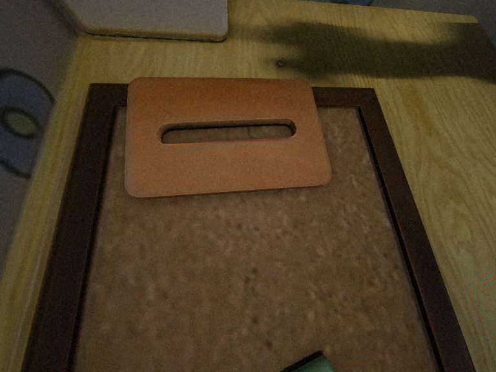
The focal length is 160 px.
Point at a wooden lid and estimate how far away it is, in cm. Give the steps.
Pixel: (189, 104)
Edges: (126, 137), (323, 137)
Size in pixels = 323 - 126 = 197 px
Physical size ≈ 17.6 cm
Distance = focal length · physical size / size in pixels = 160 · 17.6 / 197 = 14.3 cm
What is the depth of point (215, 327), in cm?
11.1
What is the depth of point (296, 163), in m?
0.141
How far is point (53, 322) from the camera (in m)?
0.101
